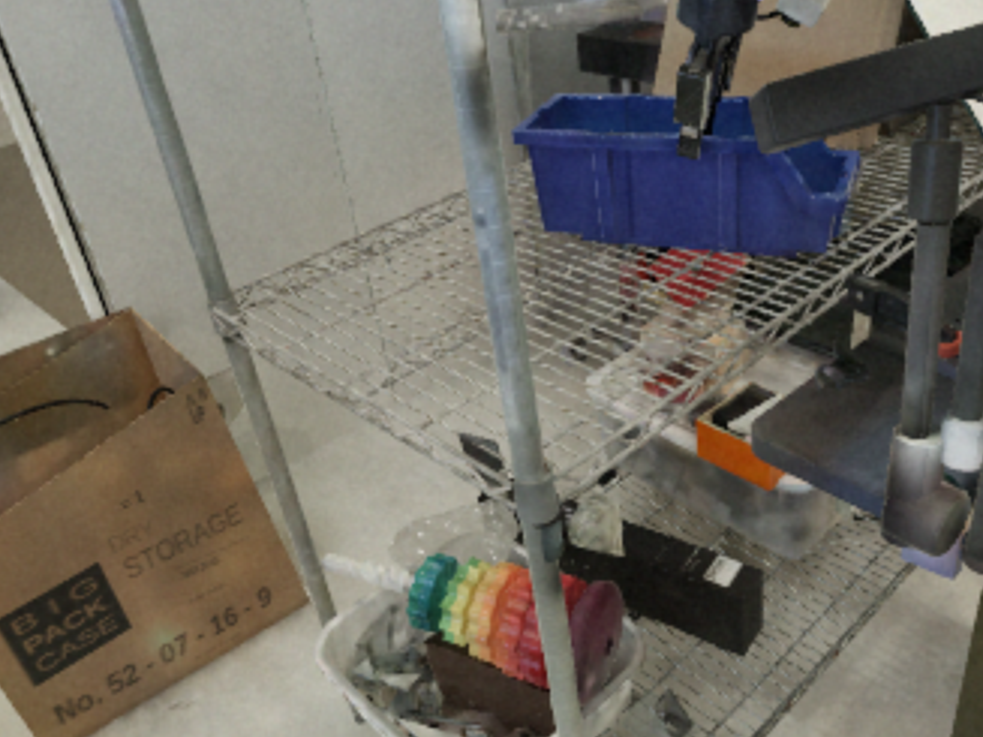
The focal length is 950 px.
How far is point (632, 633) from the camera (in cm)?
119.7
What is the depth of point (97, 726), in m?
1.448
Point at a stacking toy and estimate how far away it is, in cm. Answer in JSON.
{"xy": [446, 603], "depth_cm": 114.1}
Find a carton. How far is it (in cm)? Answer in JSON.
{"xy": [55, 521], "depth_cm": 129.7}
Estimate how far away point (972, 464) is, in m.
0.529
